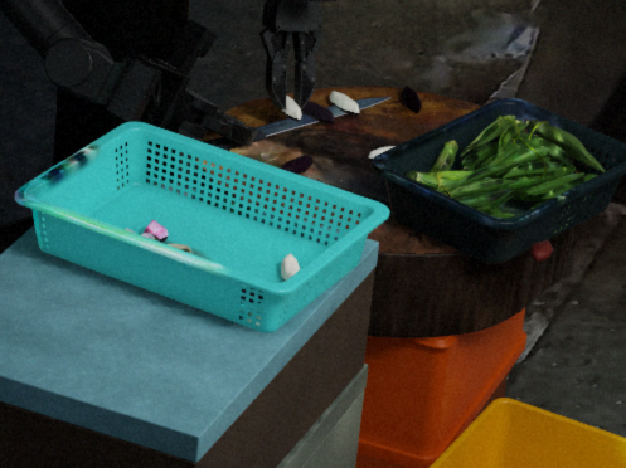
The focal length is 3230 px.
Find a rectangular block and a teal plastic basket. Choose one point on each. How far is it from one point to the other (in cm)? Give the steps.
Rectangular block: at (86, 439), depth ≈ 408.5 cm
Teal plastic basket: at (95, 222), depth ≈ 428.8 cm
Offset across the image ≈ 28.1 cm
Depth offset = 428.8 - 408.5 = 20.3 cm
Distance = sqrt(offset across the image^2 + depth offset^2) = sqrt(28.1^2 + 20.3^2) = 34.7 cm
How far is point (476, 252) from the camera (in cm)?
459.6
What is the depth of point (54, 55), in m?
4.632
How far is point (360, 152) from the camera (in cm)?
487.3
